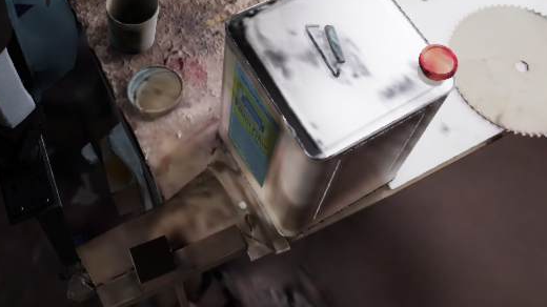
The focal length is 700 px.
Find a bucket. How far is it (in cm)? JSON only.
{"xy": [135, 15], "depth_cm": 130.9}
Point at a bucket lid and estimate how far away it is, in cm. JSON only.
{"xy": [155, 95], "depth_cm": 122.9}
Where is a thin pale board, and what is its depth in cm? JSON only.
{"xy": [440, 2], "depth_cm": 142.9}
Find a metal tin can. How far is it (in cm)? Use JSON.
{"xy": [309, 136], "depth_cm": 86.7}
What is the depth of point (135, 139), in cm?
133.7
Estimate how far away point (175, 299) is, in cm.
197.9
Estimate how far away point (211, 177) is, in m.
1.166
